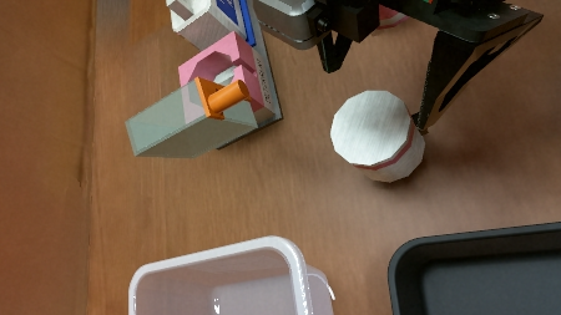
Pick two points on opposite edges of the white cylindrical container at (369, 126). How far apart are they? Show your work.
True span ≈ 8.2 cm
Endpoints: (342, 105), (418, 164)
Span in the image = √((418 - 342)² + (164 - 105)²) = 96 px
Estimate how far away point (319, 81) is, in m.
0.42
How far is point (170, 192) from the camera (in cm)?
51.4
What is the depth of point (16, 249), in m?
0.50
